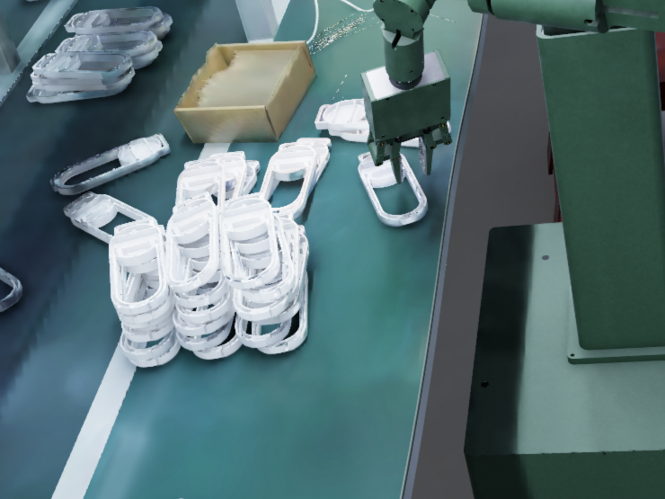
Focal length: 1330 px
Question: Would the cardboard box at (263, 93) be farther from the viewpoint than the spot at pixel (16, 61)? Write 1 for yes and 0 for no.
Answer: 0

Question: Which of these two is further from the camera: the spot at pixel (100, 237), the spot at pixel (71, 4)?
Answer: The spot at pixel (71, 4)

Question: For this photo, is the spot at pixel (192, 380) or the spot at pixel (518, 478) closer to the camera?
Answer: The spot at pixel (192, 380)

